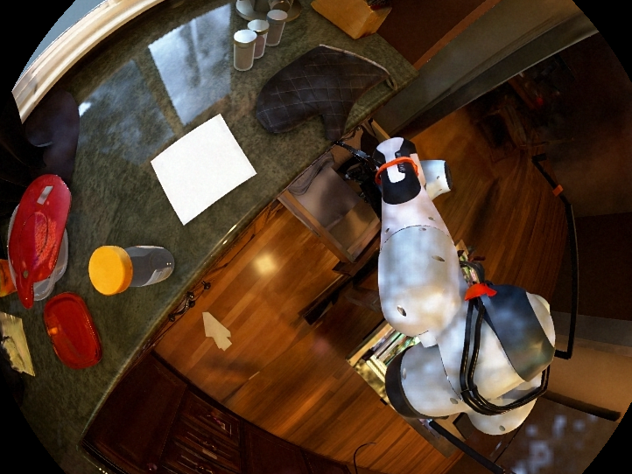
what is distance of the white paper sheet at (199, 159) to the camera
38.3cm
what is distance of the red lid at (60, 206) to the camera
23.9cm
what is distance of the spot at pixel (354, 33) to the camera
46.6cm
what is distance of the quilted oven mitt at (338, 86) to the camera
44.8cm
